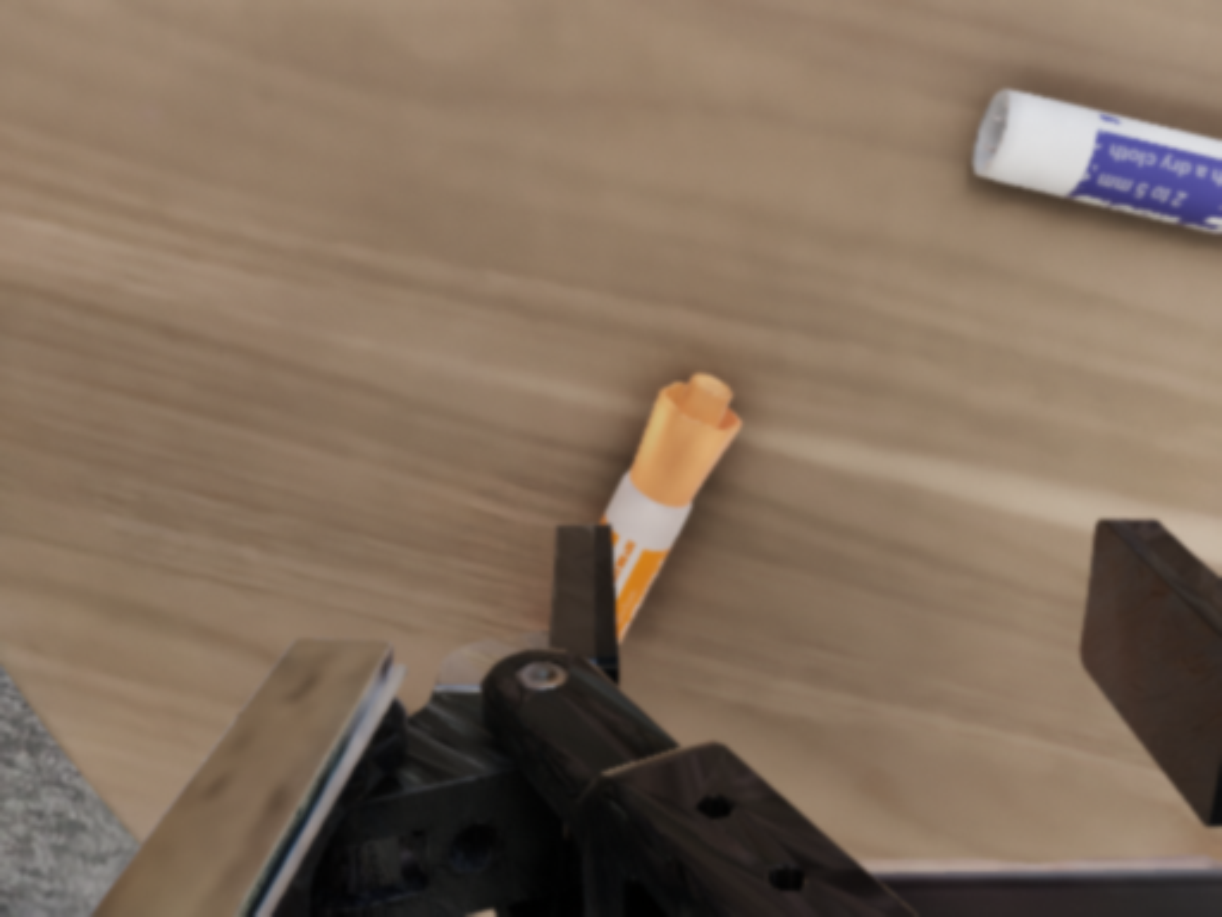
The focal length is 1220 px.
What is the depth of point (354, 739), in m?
0.102
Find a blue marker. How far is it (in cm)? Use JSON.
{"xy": [1063, 146], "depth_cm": 23.5}
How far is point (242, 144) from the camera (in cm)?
25.6
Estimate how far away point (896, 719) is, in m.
0.325
